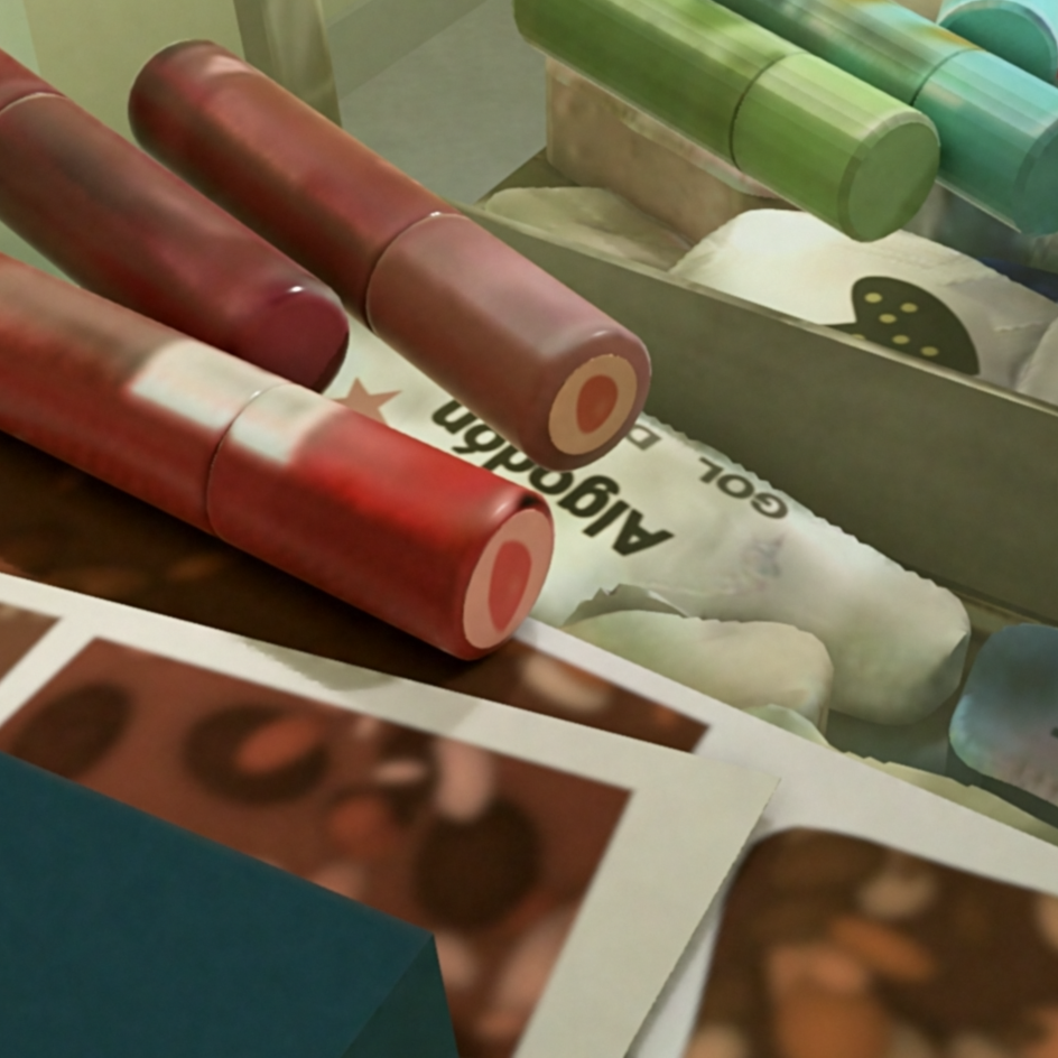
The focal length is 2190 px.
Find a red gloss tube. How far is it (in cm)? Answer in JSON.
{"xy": [404, 527], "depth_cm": 20.0}
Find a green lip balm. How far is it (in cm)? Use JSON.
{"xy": [662, 39], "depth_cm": 28.5}
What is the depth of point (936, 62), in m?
0.278
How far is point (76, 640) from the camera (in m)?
0.204
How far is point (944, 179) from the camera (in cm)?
27.7
